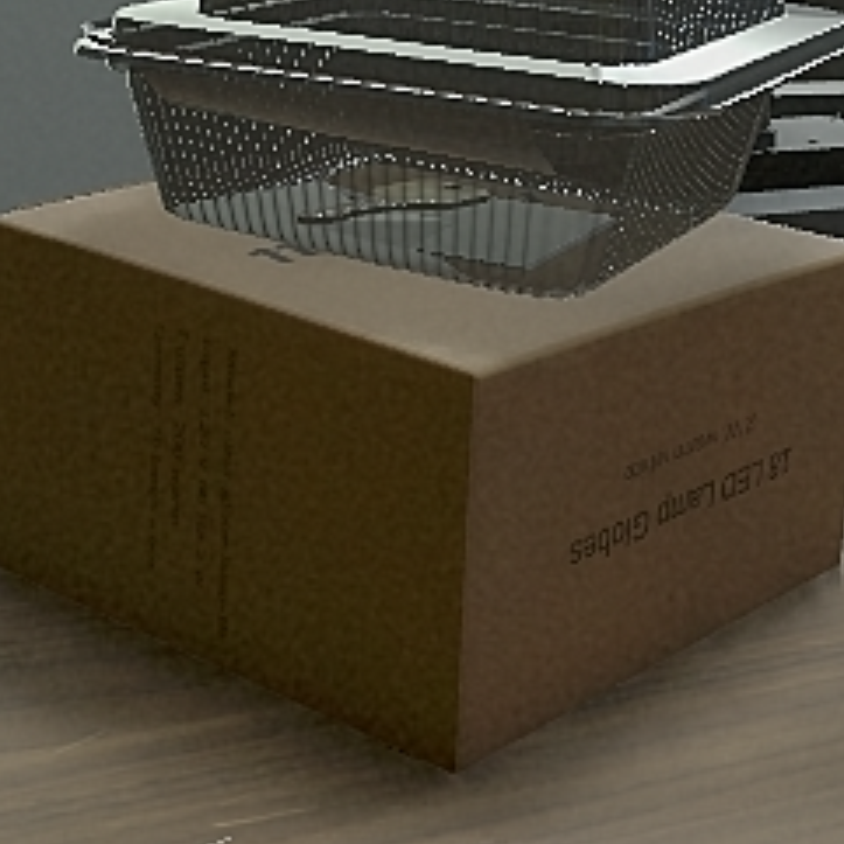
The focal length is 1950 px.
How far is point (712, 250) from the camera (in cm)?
45.6
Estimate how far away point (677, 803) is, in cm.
38.3
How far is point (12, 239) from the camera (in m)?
0.451
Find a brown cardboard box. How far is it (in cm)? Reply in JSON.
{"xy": [432, 593], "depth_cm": 38.2}
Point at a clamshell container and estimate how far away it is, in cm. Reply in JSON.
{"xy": [558, 113], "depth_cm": 37.4}
